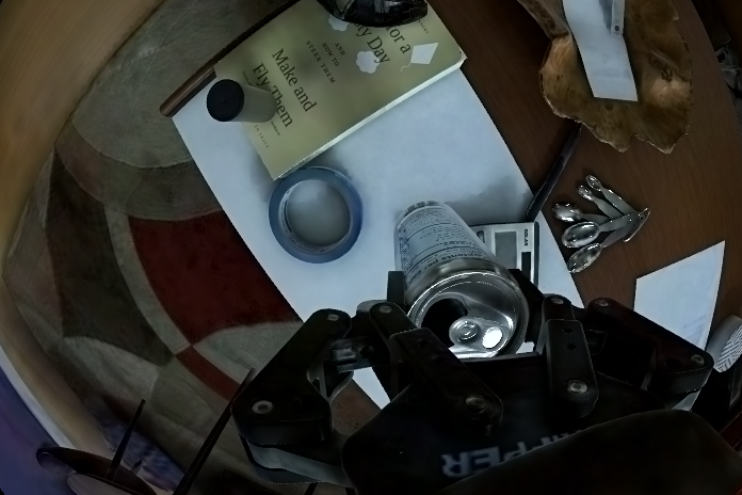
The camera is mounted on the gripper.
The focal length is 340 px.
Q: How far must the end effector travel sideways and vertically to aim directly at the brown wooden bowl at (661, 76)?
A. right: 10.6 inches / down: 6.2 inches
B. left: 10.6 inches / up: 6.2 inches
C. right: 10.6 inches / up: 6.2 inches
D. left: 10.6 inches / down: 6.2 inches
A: C
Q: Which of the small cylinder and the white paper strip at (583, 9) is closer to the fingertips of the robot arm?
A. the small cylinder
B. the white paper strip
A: A
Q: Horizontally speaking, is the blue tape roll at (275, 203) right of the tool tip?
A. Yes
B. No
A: B
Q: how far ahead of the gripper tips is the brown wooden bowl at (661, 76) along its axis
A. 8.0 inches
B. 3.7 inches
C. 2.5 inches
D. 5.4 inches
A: D
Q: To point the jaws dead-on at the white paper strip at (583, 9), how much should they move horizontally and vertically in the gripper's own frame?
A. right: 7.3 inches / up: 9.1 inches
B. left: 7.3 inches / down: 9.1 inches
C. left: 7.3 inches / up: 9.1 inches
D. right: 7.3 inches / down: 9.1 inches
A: A
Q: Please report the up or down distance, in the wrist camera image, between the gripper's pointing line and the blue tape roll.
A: Up: 0.5 inches
